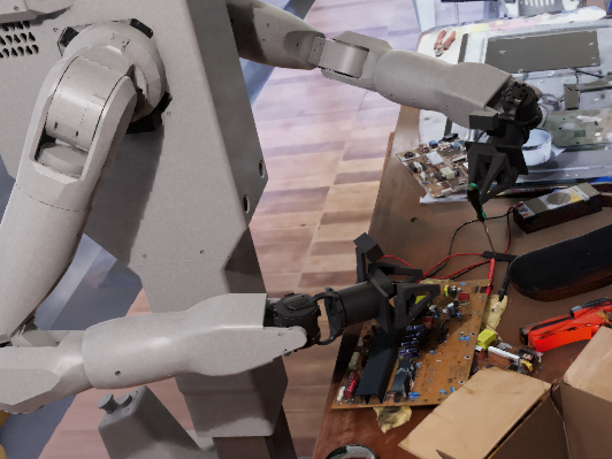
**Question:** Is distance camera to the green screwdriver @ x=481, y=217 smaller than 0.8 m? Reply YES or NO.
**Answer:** NO

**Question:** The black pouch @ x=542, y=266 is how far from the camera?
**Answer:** 1.7 m

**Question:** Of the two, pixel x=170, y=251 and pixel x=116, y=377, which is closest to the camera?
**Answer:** pixel x=116, y=377

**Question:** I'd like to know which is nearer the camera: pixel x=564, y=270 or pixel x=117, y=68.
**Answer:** pixel x=117, y=68

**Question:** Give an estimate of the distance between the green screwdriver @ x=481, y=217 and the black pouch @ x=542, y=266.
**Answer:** 0.2 m

